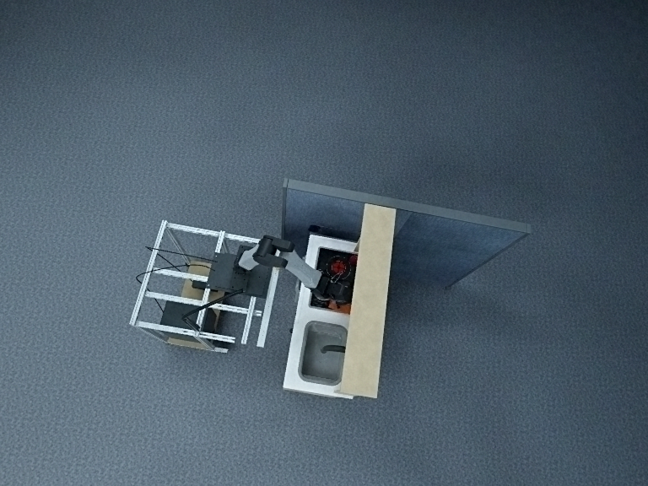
From where this photo was taken, how far away is point (143, 121) (feet)? approximately 9.0 ft
How far apart are point (132, 266) and point (143, 121) in real space, point to point (feet)? approximately 3.2 ft
Point (46, 357) — depth (feet)? approximately 7.2 ft
